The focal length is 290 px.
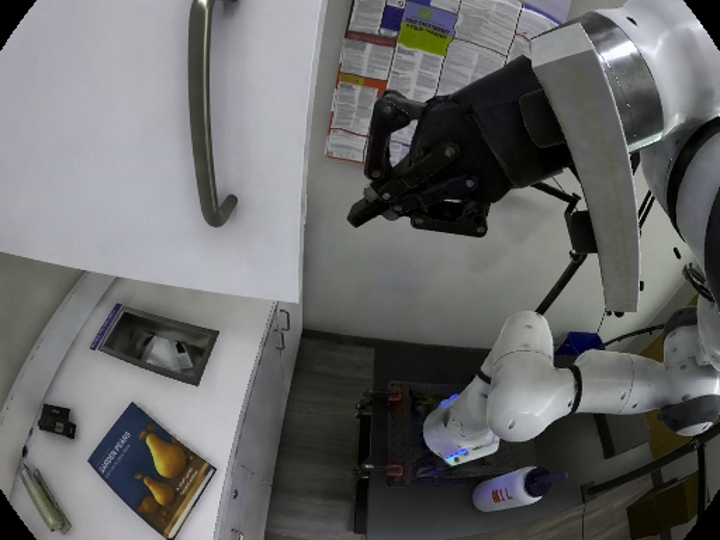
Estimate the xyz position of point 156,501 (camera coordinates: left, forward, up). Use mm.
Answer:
(379, 321, -431)

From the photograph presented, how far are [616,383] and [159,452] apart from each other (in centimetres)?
82.2

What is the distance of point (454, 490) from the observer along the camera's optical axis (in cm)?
56.4

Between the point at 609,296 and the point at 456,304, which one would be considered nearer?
the point at 609,296

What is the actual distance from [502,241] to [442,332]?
68.2cm

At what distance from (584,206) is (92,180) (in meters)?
1.474

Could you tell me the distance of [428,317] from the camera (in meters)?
1.525

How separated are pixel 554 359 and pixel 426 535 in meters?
0.800

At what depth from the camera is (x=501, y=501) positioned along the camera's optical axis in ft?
1.452

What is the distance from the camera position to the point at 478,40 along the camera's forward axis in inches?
25.51

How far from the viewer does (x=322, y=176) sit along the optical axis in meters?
1.025

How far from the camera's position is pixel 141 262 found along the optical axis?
0.167m

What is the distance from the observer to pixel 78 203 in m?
0.130

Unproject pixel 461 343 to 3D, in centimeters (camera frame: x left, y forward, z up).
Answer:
(-63.4, 168.9, -45.9)

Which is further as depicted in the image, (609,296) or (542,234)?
(542,234)

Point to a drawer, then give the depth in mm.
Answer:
[232, 526], 435 mm

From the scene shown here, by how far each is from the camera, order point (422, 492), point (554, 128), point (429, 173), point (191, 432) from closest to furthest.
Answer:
point (554, 128) < point (429, 173) < point (191, 432) < point (422, 492)

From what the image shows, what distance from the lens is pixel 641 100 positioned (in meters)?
0.073

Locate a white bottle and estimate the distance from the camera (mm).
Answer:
[494, 499], 464 mm

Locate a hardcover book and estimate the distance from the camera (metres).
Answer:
(158,483), 0.349 metres
